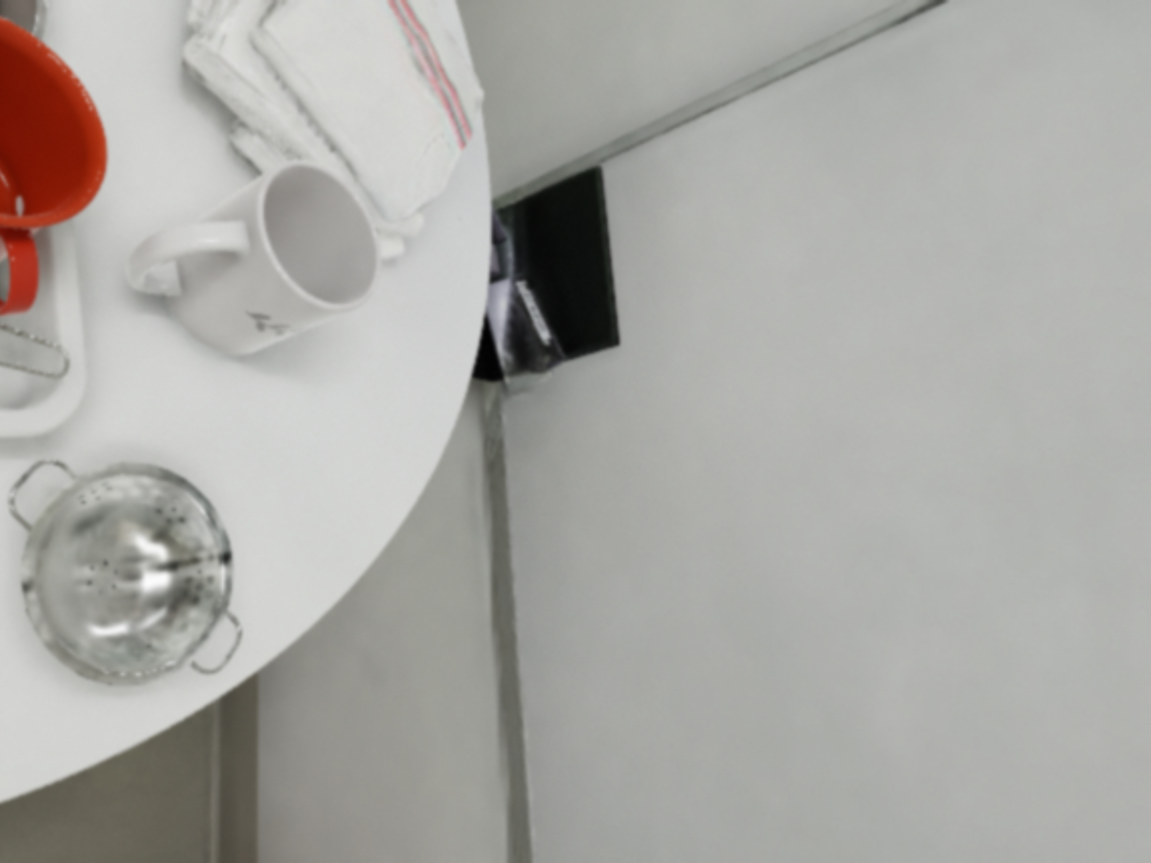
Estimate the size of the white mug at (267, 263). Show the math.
Real size: about 12.2 cm
Edges: (174, 316), (367, 208)
Size in pixels = sqrt((367 - 174)^2 + (316 - 208)^2) = 221 px
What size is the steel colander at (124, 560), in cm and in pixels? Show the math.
Real size: about 10.0 cm
Edges: (109, 463), (144, 682)
Size in pixels = sqrt((144 - 109)^2 + (682 - 463)^2) = 222 px
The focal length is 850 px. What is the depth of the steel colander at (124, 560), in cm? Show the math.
Depth = focal length * real size / size in pixels = 850 * 10.0 / 222 = 38.3 cm
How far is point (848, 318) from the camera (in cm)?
72.0
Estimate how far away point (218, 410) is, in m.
0.49
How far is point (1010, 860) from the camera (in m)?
0.59
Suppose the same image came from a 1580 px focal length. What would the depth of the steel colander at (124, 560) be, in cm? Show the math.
Depth = focal length * real size / size in pixels = 1580 * 10.0 / 222 = 71.2 cm
